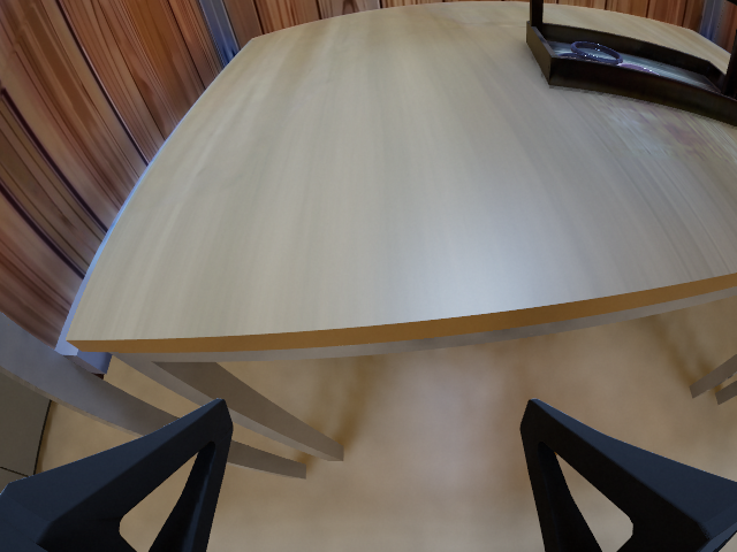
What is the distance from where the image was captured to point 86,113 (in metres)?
0.293

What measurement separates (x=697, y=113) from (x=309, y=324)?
1.442 feet

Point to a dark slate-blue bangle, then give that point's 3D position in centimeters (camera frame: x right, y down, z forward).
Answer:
[601, 48], at (30.0, -29.3, 31.4)

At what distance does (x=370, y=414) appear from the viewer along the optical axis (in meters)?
0.852

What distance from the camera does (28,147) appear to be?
21.6 cm

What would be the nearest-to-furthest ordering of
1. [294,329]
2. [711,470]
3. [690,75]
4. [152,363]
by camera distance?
[294,329] → [152,363] → [690,75] → [711,470]

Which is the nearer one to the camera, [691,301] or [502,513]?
[691,301]

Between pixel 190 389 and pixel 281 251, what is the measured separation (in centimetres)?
20.2

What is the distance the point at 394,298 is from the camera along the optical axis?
0.173 metres

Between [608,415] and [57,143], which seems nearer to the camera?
[57,143]

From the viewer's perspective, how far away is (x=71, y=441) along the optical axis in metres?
0.900

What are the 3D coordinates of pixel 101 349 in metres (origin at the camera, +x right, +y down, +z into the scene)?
(-0.199, 0.055, 0.206)

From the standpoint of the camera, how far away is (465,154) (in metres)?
0.230

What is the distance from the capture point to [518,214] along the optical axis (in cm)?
19.0

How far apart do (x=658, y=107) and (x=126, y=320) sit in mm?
507

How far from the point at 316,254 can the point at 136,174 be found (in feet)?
1.231

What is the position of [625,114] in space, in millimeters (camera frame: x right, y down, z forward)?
(239, -150, 240)

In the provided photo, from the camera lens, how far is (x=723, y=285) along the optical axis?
14.6 centimetres
